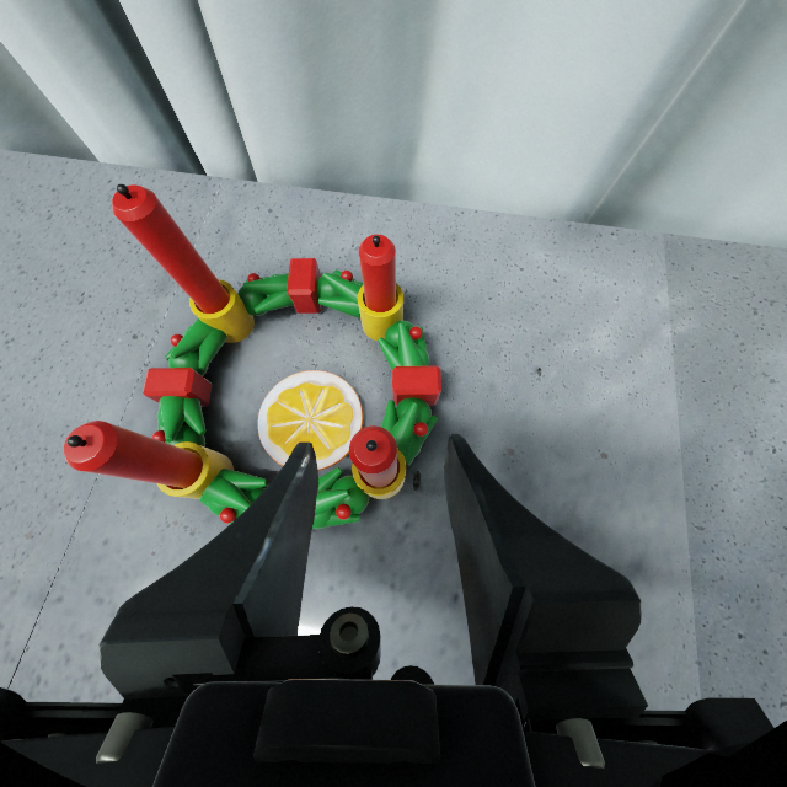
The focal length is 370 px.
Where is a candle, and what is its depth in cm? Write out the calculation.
Position in the image: (373, 443)
Endpoints: (349, 456), (397, 456)
Span in pixels = 397 - 349 = 48 px
Real span ≈ 1.6 cm
Distance = focal length · real span / span in pixels = 370 · 1.6 / 48 = 12.3 cm
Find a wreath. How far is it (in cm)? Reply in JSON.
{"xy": [342, 290], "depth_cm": 20.3}
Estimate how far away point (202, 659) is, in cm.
6.0
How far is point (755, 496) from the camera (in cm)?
18.7
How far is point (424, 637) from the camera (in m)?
0.169
